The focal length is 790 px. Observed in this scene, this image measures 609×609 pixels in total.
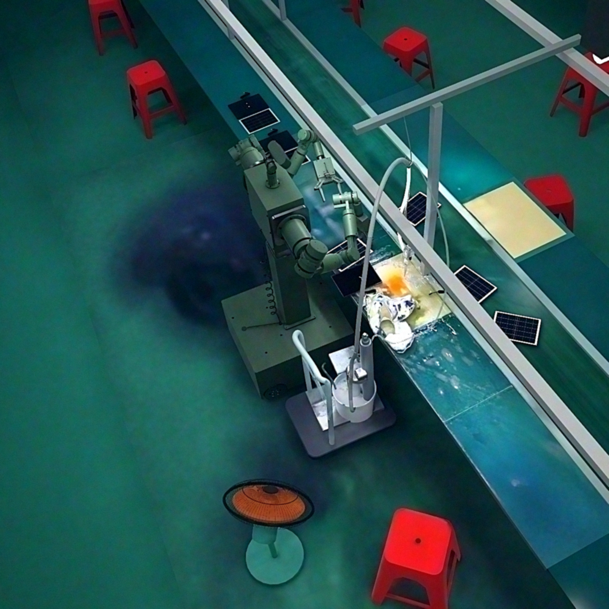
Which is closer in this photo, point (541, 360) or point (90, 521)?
point (541, 360)

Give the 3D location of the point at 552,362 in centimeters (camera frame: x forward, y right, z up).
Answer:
(350.1, 109.9, -25.8)

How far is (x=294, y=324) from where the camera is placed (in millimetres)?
4244

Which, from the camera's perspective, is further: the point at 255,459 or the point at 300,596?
the point at 255,459

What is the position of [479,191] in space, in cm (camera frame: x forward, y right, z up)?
(418.6, 92.9, 59.9)

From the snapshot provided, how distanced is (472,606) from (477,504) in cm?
49.6

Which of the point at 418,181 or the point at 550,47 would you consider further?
the point at 418,181

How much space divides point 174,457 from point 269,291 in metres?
1.033

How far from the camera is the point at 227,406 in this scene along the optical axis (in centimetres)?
435.5

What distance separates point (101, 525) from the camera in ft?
13.093

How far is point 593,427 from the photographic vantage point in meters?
3.290

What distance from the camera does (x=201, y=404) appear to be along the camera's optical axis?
14.364ft

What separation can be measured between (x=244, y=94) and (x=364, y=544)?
108.00 inches

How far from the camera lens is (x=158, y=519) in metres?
3.982

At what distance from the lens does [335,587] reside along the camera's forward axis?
3689 mm

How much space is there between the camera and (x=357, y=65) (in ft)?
16.297

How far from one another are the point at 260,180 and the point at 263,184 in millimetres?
33
